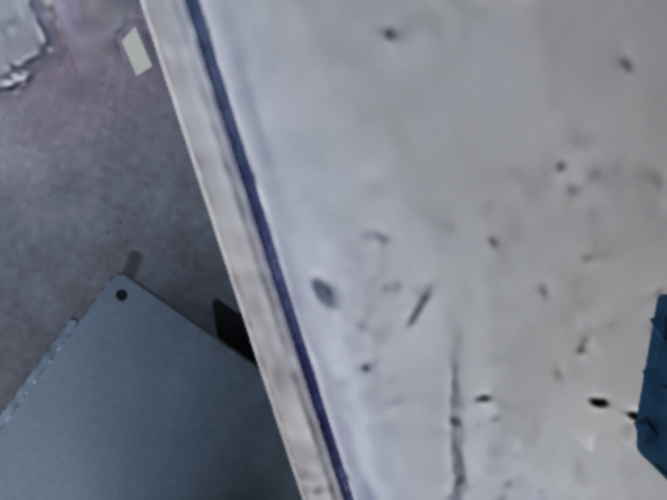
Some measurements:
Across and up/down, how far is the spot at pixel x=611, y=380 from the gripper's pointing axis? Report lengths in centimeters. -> 13.7 cm to the right, 7.9 cm down.
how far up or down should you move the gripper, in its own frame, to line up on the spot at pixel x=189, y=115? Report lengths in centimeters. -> 1.0 cm up.
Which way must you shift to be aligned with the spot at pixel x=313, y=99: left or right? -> Right.
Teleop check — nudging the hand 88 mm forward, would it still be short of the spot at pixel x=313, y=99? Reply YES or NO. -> YES.
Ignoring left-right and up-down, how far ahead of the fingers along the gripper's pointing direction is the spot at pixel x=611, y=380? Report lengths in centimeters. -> 19.1 cm.
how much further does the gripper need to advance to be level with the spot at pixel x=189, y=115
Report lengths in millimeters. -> 195 mm.
